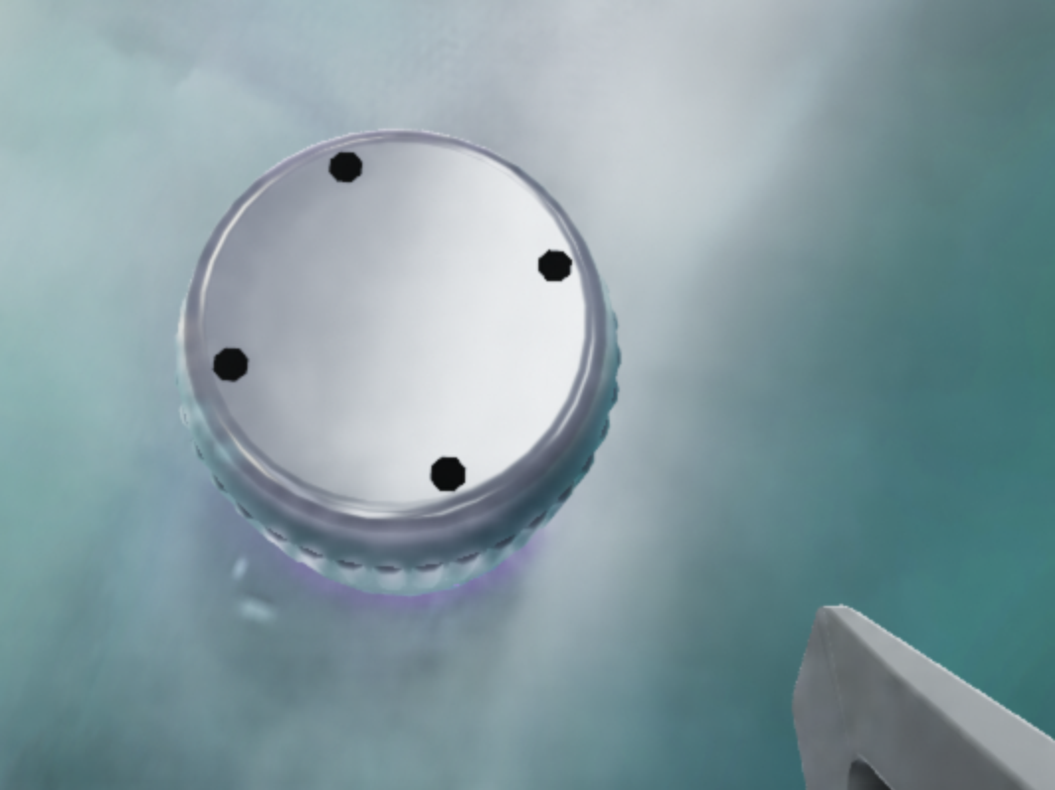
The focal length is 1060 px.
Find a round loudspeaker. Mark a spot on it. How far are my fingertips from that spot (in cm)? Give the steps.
Where the fingertips would meet: pixel (373, 644), depth ≈ 11.0 cm
Round loudspeaker: pixel (398, 301), depth ≈ 12.8 cm
Forward = object depth − fingertip depth = 12.8 − 11.0 = 1.8 cm
Right of the fingertips ≈ 0.2 cm
Down from the fingertips ≈ -3.7 cm
Straight-line distance = √(forward² + right² + down²) = √(1.8² + 0.2² + (-3.7)²) = 4.1 cm
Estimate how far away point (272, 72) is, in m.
0.21
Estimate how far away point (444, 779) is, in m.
0.17
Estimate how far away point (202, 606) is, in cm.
18.2
